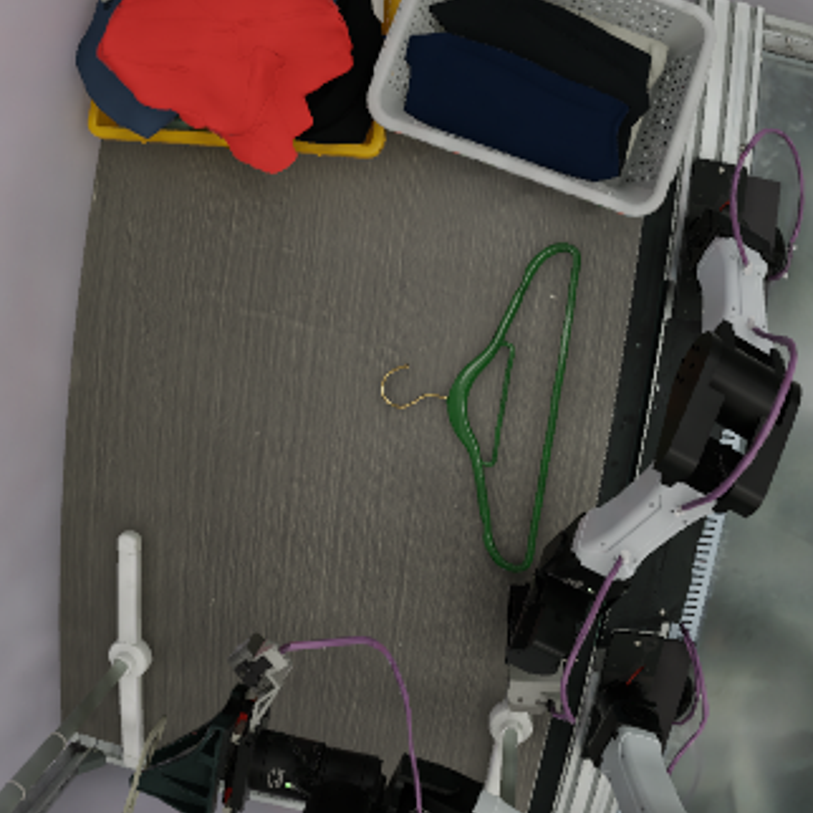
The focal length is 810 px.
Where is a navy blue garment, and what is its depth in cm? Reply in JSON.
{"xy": [581, 127], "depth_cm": 89.1}
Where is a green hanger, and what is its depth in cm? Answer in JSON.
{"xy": [473, 364], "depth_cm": 97.7}
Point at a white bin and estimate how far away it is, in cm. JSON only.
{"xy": [647, 183], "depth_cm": 88.4}
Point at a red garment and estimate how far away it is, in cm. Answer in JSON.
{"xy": [210, 44], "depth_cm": 81.2}
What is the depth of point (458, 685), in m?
1.010
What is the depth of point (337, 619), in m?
1.012
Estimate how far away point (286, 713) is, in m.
1.024
